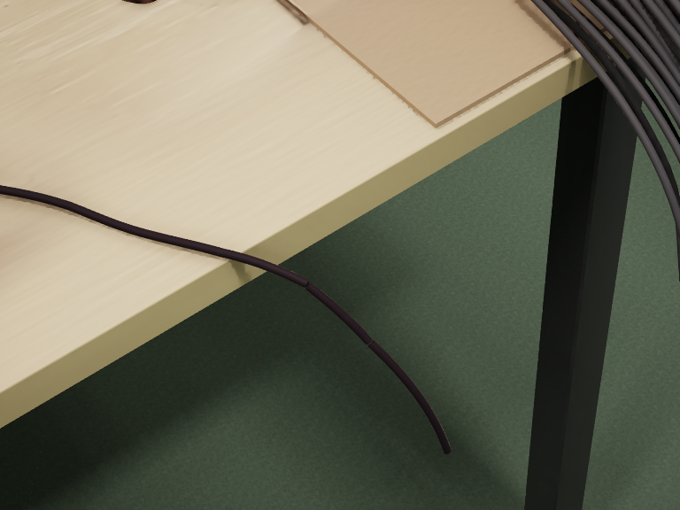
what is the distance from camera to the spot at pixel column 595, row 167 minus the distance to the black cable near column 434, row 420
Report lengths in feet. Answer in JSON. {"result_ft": 0.7}
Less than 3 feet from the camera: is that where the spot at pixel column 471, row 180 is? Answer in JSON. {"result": false}
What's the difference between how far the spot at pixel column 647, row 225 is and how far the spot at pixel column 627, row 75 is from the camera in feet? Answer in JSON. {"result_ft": 3.1}
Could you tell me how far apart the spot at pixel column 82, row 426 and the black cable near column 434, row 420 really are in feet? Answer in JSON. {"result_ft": 2.9}
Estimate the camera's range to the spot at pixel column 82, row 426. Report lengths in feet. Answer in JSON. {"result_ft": 5.2}
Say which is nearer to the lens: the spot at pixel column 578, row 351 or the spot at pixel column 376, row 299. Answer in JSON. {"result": "spot at pixel column 578, row 351"}
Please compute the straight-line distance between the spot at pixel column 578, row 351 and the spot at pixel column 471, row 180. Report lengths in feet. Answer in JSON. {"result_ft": 2.1}
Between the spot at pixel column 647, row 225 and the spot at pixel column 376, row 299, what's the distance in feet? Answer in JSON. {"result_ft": 1.1}
